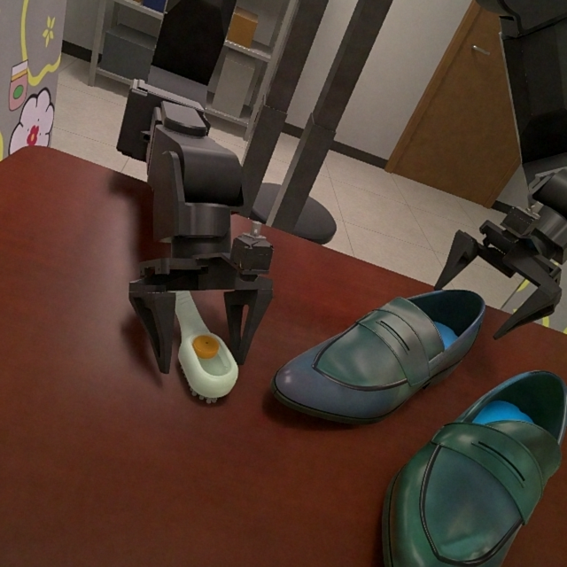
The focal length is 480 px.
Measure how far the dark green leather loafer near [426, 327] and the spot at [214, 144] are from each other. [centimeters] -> 29.4
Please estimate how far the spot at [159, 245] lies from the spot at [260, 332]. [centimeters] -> 18.0
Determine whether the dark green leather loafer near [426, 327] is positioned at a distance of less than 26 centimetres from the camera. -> No.
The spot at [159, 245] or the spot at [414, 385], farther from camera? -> spot at [159, 245]
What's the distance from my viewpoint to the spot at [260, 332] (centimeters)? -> 55.9
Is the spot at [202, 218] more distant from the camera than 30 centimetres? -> Yes.
